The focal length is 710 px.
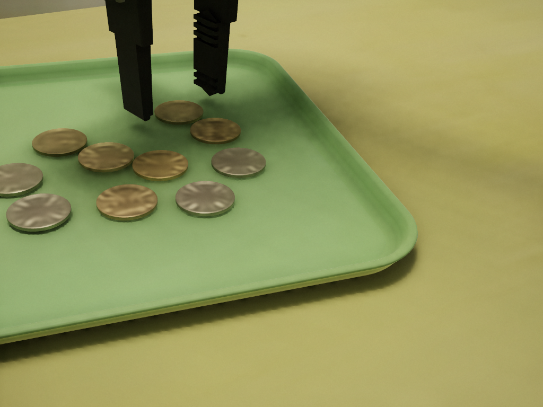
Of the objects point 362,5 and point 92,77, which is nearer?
point 92,77

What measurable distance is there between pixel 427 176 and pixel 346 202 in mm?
48

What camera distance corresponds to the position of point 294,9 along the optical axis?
0.50 metres

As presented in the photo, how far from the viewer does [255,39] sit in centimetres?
45.0

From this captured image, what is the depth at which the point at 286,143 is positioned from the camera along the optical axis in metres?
0.33

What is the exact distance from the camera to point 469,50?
17.82 inches

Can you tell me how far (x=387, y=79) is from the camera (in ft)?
1.34

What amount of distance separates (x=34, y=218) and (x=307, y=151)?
0.12m

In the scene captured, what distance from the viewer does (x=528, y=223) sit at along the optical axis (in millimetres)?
292

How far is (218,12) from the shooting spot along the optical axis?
1.101 feet

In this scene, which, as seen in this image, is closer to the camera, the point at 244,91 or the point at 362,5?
the point at 244,91

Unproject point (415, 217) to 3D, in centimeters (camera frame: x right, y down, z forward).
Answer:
(5.9, 0.6, 29.2)

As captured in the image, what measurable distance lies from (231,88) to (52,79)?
95mm

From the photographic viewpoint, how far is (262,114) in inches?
14.08

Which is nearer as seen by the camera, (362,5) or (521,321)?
(521,321)

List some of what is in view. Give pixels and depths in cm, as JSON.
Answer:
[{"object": "silver token", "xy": [37, 219], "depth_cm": 27.0}, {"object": "coin", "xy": [178, 112], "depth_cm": 35.0}]

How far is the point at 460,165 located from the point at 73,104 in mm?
191

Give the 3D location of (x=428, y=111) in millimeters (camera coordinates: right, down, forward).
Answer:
(82, -48, 375)
